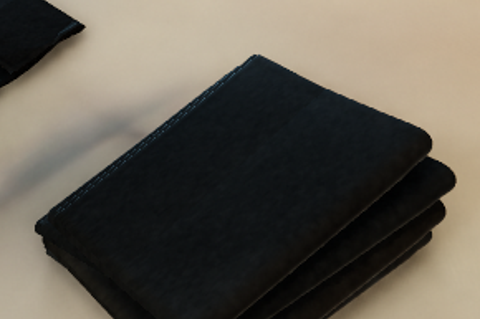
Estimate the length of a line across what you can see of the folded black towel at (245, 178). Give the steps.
Actual span ≈ 17.0 cm
Opposite edges: (117, 285), (345, 95)
Span in the image = √((345 − 117)² + (285 − 95)²) = 297 px
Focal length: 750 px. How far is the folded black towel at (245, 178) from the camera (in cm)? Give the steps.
Distance = focal length × actual span / span in the image = 750 × 17.0 / 297 = 42.9 cm
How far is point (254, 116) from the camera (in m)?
0.463
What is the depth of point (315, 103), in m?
0.447
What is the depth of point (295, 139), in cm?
42.6
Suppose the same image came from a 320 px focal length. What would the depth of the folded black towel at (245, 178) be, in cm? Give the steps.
Distance = focal length × actual span / span in the image = 320 × 17.0 / 297 = 18.3 cm
